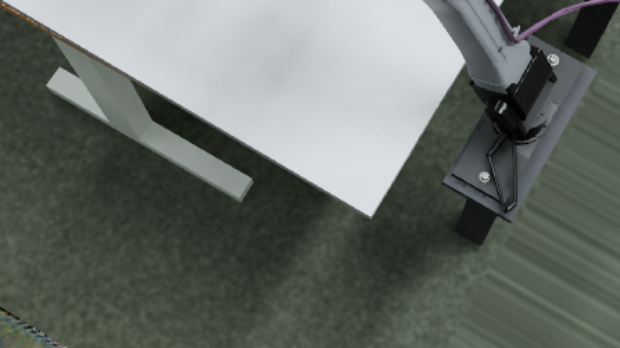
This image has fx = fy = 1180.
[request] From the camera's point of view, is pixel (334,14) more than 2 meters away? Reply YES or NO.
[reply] NO
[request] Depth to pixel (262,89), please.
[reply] It's roughly 1.47 meters from the lens.
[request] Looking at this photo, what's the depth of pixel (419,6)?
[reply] Maybe 1.49 meters.
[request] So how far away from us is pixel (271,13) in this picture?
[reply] About 1.50 meters.
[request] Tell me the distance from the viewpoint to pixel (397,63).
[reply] It's roughly 1.48 meters from the lens.
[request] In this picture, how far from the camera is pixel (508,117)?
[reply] That's 1.31 meters.
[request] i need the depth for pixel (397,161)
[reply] Roughly 1.44 meters.
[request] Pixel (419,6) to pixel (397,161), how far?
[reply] Straight line: 0.21 meters.
